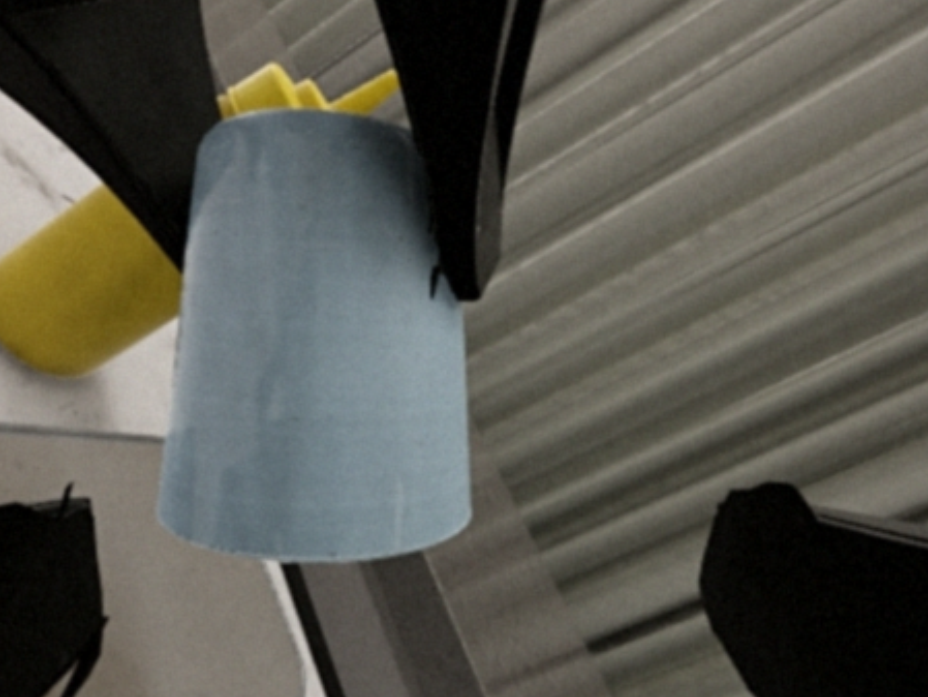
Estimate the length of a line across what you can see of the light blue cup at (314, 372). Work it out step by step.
Physical size: about 8.1 cm
Edges: (314, 107), (314, 562)
Size in the image = 562 - 107 = 455 px
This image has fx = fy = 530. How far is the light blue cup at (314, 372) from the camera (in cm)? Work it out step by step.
Distance from the camera = focal length * physical size / size in the image = 530 * 8.1 / 455 = 9.4 cm
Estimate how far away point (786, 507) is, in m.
0.069
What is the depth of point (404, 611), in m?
0.311
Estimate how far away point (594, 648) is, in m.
0.863
